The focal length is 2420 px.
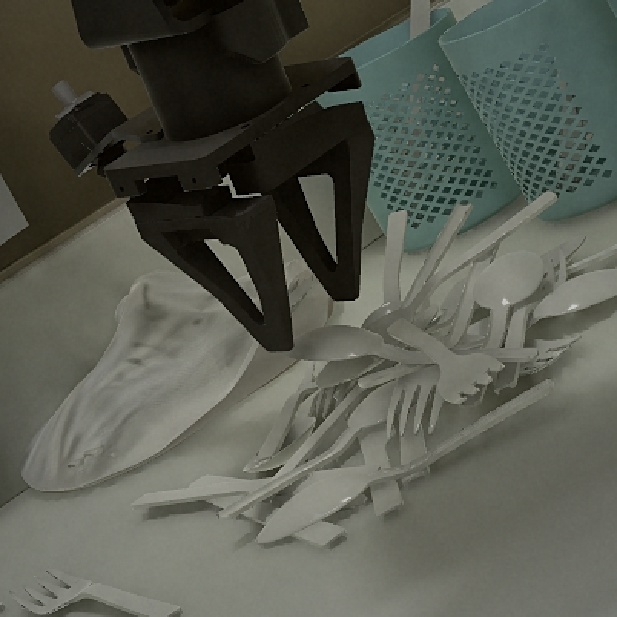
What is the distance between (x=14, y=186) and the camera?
1.288 meters

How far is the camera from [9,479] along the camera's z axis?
1.251 m

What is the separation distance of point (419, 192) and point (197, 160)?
1.129ft

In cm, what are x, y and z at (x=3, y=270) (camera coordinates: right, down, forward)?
(-16.1, -2.0, 127.5)

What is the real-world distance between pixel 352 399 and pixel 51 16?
1.186ft

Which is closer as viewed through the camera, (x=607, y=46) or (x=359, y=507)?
(x=359, y=507)

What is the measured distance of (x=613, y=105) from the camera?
3.893 ft

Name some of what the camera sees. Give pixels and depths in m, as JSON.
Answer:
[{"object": "white fork", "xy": [160, 608], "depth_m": 0.944}, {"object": "white spoon", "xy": [327, 347], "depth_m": 1.034}]

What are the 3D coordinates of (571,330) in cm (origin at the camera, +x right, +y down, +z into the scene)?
(11.2, 0.9, 103.2)

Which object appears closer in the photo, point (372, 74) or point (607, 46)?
point (607, 46)

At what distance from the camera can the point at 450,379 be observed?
985 mm

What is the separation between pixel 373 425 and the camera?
103.8 centimetres

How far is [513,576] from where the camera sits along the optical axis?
80.2 centimetres

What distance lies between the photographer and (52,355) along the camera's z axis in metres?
1.272

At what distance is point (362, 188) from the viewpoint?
1.036 meters

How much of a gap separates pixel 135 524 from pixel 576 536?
330 millimetres

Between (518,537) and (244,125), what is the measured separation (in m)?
0.239

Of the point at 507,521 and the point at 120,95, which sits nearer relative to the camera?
the point at 507,521
